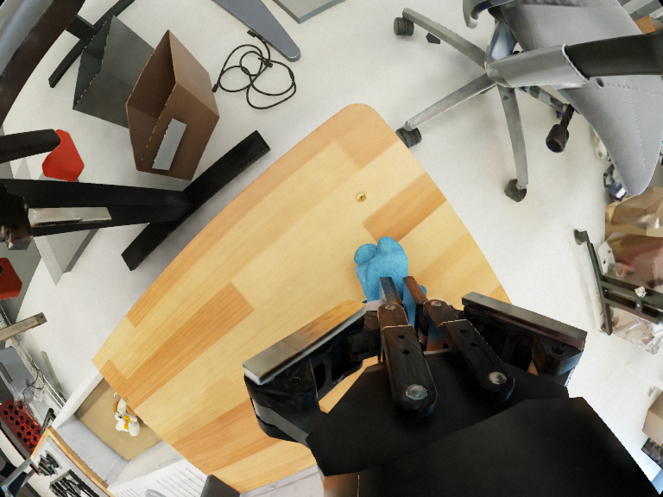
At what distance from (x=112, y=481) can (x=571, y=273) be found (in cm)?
150.4

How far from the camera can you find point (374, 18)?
0.701 meters

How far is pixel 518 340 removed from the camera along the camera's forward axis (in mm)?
95

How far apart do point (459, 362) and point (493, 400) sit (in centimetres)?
2.0

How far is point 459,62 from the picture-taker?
72.2cm

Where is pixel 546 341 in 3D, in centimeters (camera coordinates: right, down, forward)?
(8.2, 3.5, 8.2)

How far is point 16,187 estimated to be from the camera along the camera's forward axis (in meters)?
0.198

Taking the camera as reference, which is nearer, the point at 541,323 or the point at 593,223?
the point at 541,323

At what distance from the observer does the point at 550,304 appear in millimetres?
835

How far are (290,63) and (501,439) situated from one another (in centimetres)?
92.1

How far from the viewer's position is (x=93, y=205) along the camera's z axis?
1.151ft

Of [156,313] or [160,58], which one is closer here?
[156,313]

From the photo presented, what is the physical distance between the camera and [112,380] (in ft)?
0.757

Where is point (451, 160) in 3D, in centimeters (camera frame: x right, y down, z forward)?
(35.8, -26.2, 76.8)

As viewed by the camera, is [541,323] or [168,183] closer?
[541,323]

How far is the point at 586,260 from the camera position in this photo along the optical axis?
71.9cm

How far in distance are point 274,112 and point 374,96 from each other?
0.296 meters
